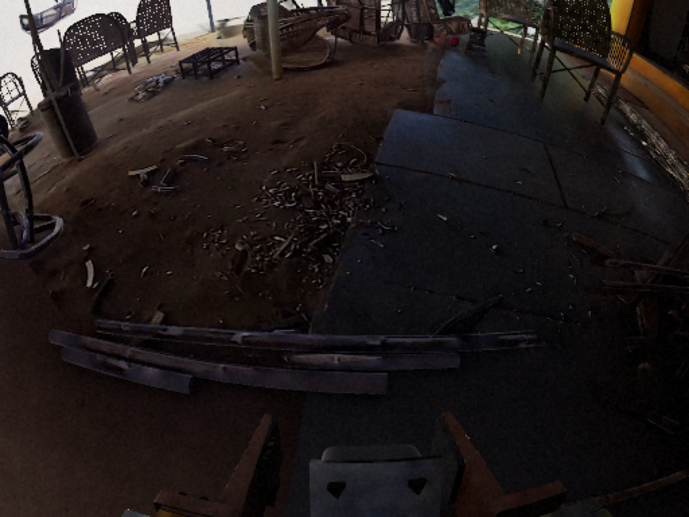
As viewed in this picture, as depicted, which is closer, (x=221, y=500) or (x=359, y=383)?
(x=221, y=500)

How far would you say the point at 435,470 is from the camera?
0.178 ft

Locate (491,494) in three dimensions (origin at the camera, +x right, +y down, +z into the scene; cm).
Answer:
(4.9, 7.9, 8.0)

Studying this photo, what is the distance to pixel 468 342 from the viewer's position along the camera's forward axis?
58.3 cm

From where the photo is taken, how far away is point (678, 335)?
0.573 meters

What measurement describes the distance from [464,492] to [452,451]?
18 mm

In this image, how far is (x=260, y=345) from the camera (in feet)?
2.015

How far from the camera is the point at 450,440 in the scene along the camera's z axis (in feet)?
0.374

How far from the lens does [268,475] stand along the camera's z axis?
10.2 centimetres

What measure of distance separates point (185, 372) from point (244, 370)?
0.454 ft

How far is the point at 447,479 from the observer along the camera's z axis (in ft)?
0.353

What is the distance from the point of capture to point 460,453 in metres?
0.105

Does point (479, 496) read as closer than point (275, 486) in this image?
Yes

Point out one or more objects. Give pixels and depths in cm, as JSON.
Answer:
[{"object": "cane stick", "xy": [617, 496], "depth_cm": 35.6}]

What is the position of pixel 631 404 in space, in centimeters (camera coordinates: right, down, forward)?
(66.4, 33.7, 48.4)

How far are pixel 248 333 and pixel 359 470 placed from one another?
612 mm

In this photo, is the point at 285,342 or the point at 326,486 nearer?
the point at 326,486

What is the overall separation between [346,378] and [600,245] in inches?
34.34
